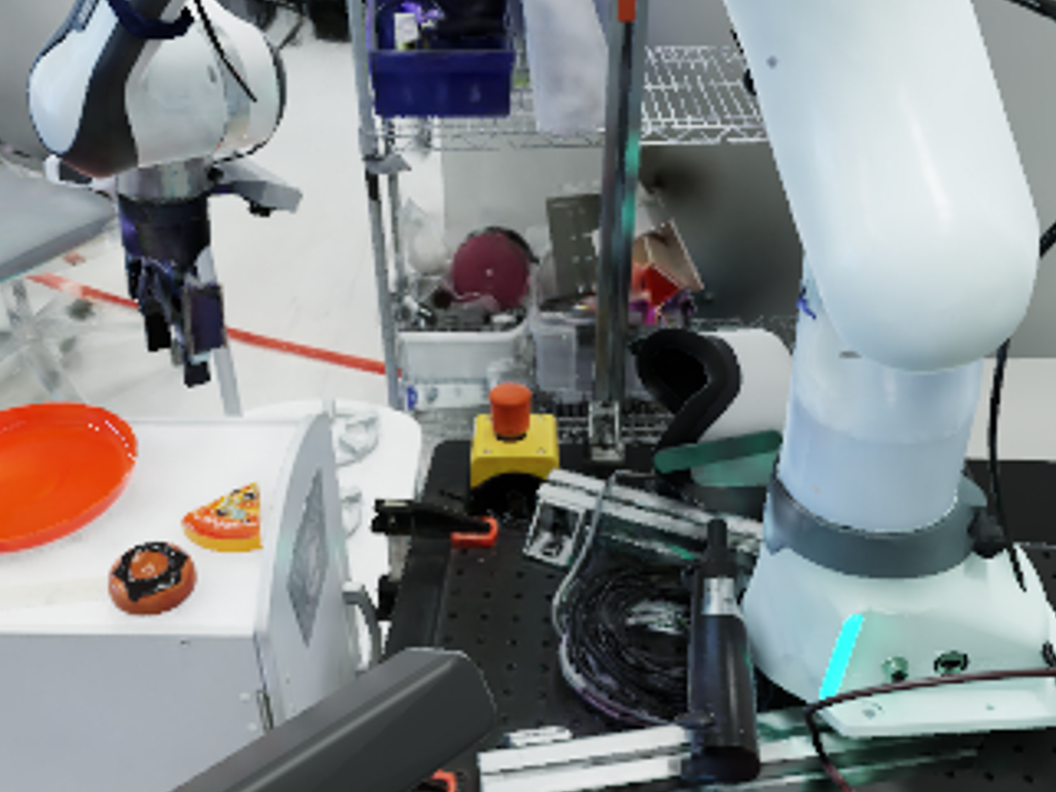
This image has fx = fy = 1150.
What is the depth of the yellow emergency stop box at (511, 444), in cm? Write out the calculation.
Physical size ≈ 11.1 cm
Edge pixels: (511, 385), (511, 509)
Size in pixels = 509 − 385 = 124 px
Distance = focal length × physical size ÷ size in pixels = 1150 × 11.1 ÷ 124 = 102.9 cm
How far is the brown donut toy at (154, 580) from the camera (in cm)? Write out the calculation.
Physical size ≈ 5.9 cm
Edge pixels: (108, 580), (197, 580)
Size in pixels = 197 − 108 = 89 px
Distance = focal length × physical size ÷ size in pixels = 1150 × 5.9 ÷ 89 = 76.2 cm
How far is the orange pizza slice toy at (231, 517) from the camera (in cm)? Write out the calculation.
Physical size ≈ 5.5 cm
Edge pixels: (185, 517), (259, 517)
Size in pixels = 259 − 185 = 74 px
Distance = focal length × physical size ÷ size in pixels = 1150 × 5.5 ÷ 74 = 85.5 cm
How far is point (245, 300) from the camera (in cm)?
285.9
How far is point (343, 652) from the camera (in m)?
1.040
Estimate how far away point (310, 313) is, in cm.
279.2
